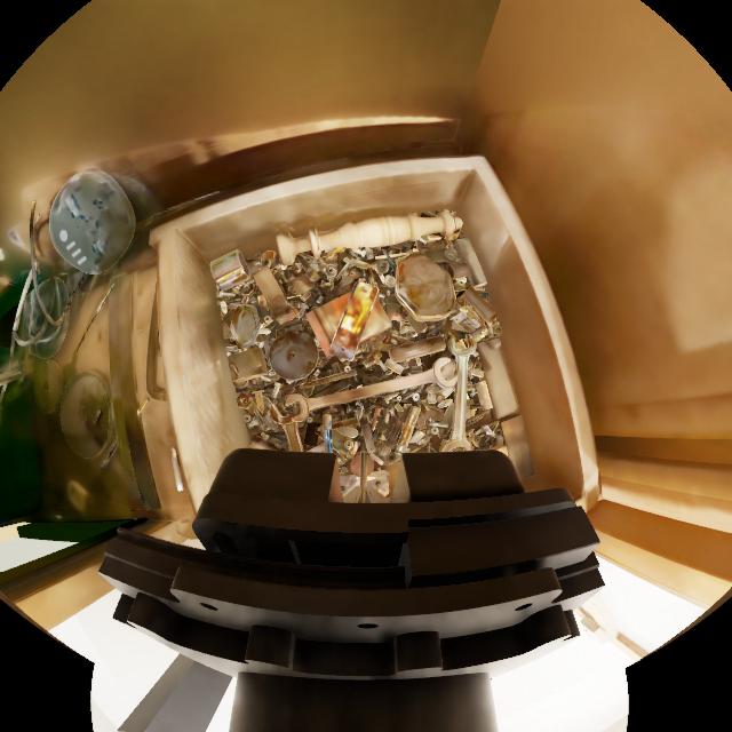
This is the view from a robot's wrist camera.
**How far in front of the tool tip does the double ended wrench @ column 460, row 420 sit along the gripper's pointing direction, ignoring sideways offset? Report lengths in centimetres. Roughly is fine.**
11 cm

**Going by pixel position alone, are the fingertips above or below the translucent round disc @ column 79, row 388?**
below

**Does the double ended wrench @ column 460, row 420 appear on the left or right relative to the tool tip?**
right

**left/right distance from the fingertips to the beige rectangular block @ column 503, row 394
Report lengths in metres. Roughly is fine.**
0.13 m right

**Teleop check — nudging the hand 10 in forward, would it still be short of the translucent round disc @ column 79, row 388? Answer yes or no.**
no

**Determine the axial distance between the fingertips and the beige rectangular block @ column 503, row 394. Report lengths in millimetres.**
131 mm

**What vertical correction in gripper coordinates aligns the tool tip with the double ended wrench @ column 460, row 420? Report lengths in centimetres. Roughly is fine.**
4 cm down

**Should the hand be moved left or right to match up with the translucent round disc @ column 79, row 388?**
left

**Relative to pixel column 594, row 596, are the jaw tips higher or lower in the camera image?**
higher

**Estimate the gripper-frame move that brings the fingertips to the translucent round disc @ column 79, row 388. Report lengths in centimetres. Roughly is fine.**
39 cm left, 4 cm down and 15 cm forward

